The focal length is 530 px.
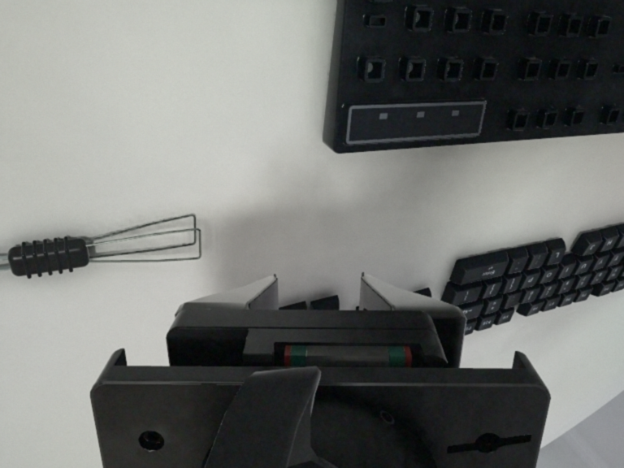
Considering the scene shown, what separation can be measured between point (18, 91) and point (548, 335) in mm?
458

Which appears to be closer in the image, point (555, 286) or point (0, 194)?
point (0, 194)

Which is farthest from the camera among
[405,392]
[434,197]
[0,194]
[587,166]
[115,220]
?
[587,166]

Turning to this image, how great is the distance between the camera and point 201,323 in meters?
0.13

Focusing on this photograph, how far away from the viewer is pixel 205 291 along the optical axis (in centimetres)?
27.7

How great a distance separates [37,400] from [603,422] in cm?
88.0

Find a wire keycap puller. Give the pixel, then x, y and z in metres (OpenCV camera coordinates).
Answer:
(53,262), at (-0.107, 0.012, 0.219)

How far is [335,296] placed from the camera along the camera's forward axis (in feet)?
1.04

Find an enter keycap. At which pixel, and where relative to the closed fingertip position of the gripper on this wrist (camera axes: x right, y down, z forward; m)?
(473, 273), offset (0.104, 0.003, 0.131)

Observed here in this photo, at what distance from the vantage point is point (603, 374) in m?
0.60

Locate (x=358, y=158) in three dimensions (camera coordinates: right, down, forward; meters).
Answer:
(0.023, -0.038, 0.266)

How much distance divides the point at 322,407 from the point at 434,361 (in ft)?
0.09

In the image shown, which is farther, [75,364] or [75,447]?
[75,447]

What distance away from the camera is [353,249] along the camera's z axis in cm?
30.5

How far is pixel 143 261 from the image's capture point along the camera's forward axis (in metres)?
0.24

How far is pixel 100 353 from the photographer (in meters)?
0.27

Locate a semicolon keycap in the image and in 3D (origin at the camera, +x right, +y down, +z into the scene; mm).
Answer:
[534,253], at (155, 13, 367)

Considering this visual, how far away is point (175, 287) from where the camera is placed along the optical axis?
0.27 metres

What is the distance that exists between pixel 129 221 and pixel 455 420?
0.17 m

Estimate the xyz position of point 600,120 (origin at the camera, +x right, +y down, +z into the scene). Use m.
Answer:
(0.151, -0.059, 0.276)
